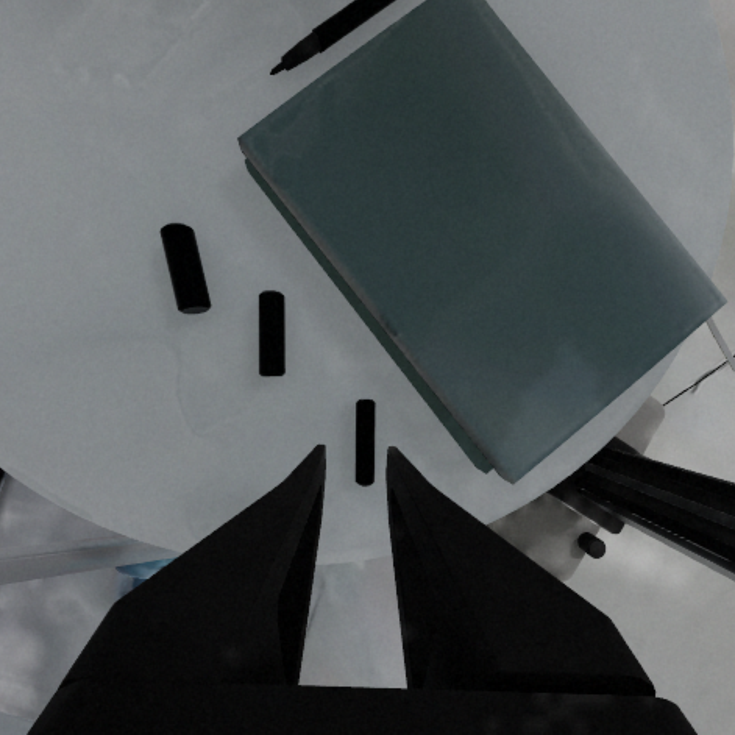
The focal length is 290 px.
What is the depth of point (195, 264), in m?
0.146
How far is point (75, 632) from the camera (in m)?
0.597
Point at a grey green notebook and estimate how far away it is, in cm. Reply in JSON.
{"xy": [464, 152], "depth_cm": 14.5}
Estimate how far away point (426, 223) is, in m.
0.143
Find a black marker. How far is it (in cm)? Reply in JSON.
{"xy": [342, 21], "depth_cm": 15.7}
